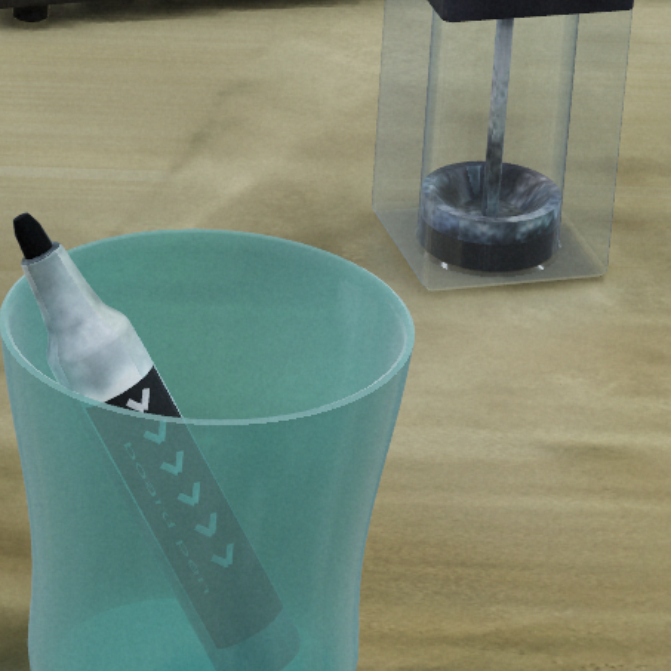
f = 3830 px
[request] Compute the depth of the teal cup @ (264, 542) in camera coordinates. Reply in plain English.
[reply] The range from the camera to the teal cup @ (264, 542) is 690 mm.
[request] Compute the depth of the point at (360, 25) in camera coordinates. Reply in plain English.
[reply] The range from the camera to the point at (360, 25) is 1031 mm.
[request] Compute the depth of the point at (65, 117) in camera coordinates. Reply in plain English.
[reply] The range from the camera to the point at (65, 117) is 970 mm.
[request] Compute the depth of the point at (630, 105) in camera coordinates. Reply in plain English.
[reply] The range from the camera to the point at (630, 105) is 994 mm.
[request] Compute the depth of the point at (160, 11) in camera coordinates. Reply in plain English.
[reply] The range from the camera to the point at (160, 11) is 1033 mm.
